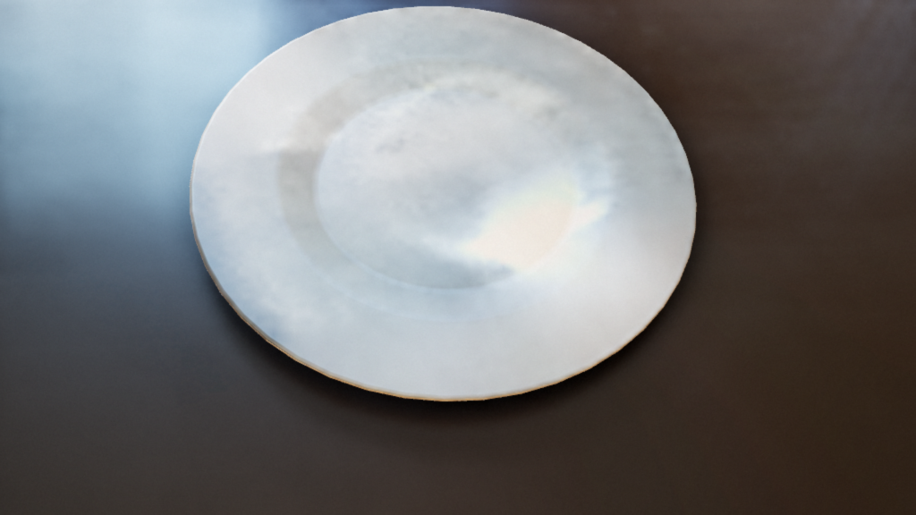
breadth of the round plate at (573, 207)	17 centimeters
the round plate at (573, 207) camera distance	27 centimeters
